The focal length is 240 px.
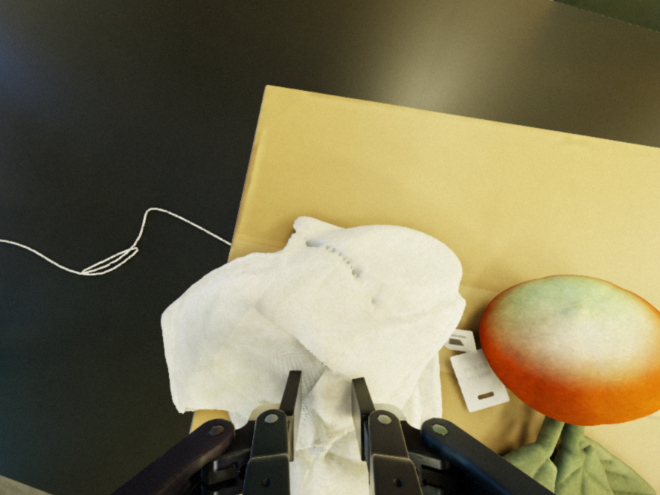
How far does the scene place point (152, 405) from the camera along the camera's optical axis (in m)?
0.395

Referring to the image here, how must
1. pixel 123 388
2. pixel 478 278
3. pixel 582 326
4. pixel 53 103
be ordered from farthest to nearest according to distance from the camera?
1. pixel 53 103
2. pixel 123 388
3. pixel 478 278
4. pixel 582 326

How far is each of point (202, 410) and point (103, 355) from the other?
1.325 feet

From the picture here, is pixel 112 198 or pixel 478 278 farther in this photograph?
pixel 112 198

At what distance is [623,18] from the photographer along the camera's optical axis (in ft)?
2.075

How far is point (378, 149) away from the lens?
0.680 feet

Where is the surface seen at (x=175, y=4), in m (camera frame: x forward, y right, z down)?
(0.530, -0.330, -0.508)

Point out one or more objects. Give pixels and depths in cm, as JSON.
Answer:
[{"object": "plush radish", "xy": [558, 339], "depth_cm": 13.5}]

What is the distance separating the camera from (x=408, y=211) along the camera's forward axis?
199 millimetres

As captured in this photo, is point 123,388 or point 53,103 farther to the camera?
point 53,103

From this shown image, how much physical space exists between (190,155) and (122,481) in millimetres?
597

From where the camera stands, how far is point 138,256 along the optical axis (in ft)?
1.437

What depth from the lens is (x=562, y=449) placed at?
162mm

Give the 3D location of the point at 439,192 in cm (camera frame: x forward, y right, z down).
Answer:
(20.4, 8.7, -4.3)

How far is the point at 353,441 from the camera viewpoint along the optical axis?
0.141 metres

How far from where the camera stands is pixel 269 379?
139mm

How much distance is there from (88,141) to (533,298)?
2.374ft

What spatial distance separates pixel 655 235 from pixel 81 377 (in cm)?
77.0
